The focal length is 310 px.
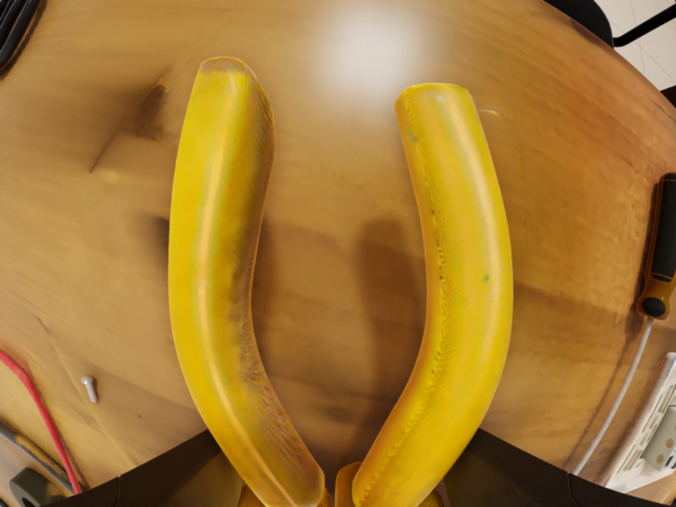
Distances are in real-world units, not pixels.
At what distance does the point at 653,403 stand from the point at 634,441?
2.1 centimetres

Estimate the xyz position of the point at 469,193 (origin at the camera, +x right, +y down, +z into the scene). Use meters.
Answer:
(0.018, -0.008, 0.040)

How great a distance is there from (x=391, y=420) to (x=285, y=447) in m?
0.02

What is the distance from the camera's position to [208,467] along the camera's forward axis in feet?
0.14

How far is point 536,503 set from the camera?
2.7 cm

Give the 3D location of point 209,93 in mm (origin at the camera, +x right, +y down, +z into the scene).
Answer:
(-18, -23, 37)

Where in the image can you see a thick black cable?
(64, 474)

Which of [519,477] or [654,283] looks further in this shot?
[654,283]

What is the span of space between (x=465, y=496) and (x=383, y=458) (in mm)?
20

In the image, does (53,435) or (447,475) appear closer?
(447,475)

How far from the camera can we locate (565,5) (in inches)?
11.93

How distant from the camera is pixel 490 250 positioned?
0.132ft

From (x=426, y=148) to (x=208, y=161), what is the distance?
0.03 metres

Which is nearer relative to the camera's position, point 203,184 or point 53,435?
point 203,184

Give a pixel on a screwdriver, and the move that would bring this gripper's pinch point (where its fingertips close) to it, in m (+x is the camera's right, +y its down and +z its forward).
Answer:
(656, 300), offset (0.114, -0.028, 0.002)

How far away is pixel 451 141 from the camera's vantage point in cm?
3.9

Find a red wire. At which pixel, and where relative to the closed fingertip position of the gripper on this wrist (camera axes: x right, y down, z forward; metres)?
(33, 390), offset (-0.134, 0.016, 0.014)

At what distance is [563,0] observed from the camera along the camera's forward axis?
0.30 metres

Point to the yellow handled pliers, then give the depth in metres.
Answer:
[202,330], 0.042 metres

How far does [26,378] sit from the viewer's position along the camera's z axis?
0.261 feet

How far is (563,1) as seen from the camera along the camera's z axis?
30.2cm
